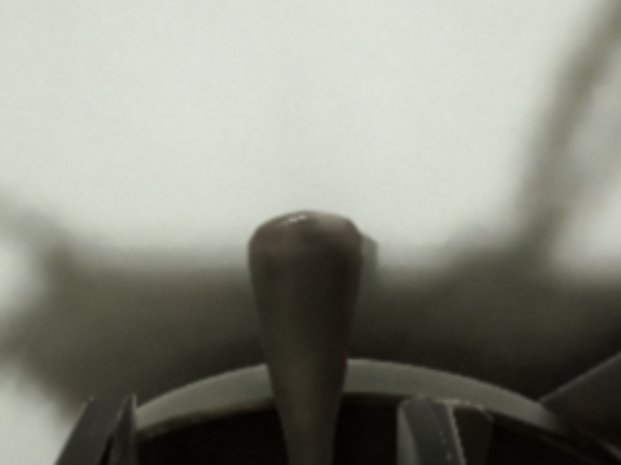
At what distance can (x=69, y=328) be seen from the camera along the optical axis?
0.277 metres

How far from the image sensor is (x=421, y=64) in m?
0.231

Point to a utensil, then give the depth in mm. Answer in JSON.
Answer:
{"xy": [287, 300], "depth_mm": 214}

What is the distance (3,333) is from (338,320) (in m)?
0.099

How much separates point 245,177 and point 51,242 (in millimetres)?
48

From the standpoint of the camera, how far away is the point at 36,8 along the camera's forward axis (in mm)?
225

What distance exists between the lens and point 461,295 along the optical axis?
269 millimetres

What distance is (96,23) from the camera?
0.227m

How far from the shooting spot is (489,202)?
0.252 m

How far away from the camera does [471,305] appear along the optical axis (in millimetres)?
271

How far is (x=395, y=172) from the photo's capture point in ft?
0.813

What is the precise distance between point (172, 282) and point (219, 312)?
0.014 meters

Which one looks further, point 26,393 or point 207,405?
point 26,393

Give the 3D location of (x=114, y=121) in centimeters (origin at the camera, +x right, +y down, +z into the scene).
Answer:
(-4.1, -2.3, 24.1)

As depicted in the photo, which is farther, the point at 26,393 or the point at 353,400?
the point at 26,393

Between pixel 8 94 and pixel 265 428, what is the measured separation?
0.357ft

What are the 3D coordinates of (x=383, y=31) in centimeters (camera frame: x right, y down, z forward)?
(1.4, -4.0, 22.7)
